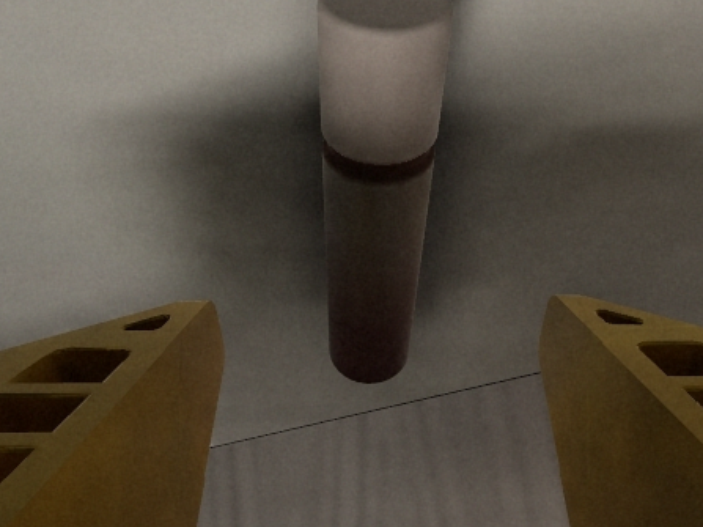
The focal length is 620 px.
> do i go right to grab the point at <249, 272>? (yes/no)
No.
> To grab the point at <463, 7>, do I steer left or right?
Right.
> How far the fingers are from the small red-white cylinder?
1.9 inches.
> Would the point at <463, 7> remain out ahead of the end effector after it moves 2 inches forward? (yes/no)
No.
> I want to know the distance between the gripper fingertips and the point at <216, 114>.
2.0 inches.
